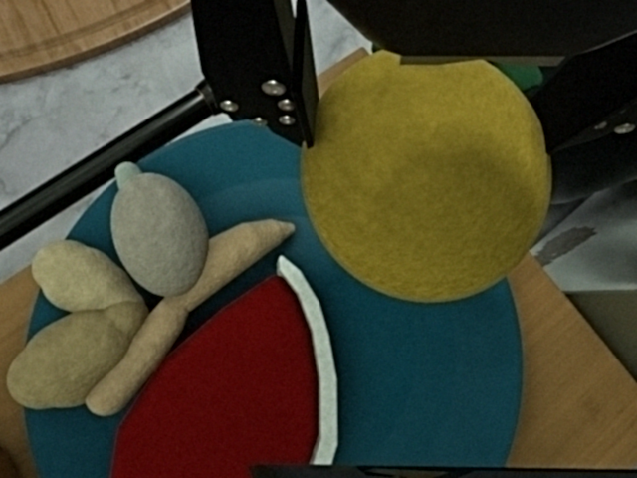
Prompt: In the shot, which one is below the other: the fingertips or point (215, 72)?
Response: In the shot, the fingertips are below point (215, 72).

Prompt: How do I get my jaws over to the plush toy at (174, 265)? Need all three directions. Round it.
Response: 4 inches to the left, 2 inches down and 1 inch forward in the gripper frame.

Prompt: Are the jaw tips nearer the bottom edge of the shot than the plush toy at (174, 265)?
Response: No.

